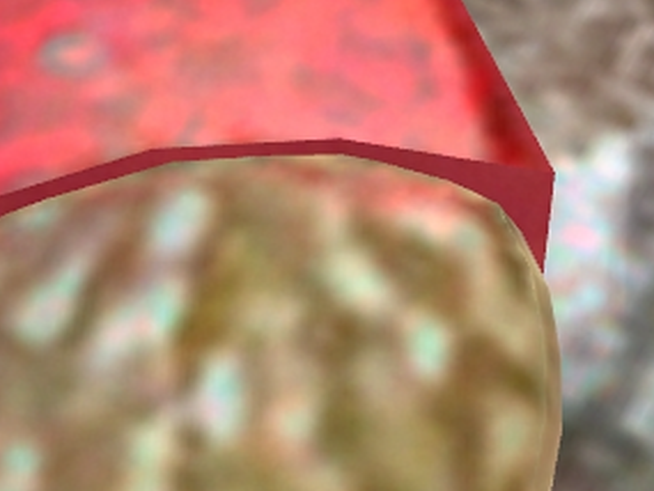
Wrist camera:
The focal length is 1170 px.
(1) Estimate depth: the spot at pixel (81, 170). I need it in millimeters.
Solution: 113 millimetres
(2) Estimate the camera's range to the spot at pixel (421, 99). I need it in millimeters.
Solution: 113 millimetres
(3) In this picture, how far from the camera is the spot at pixel (379, 361)? I need it in millimeters.
Solution: 103 millimetres
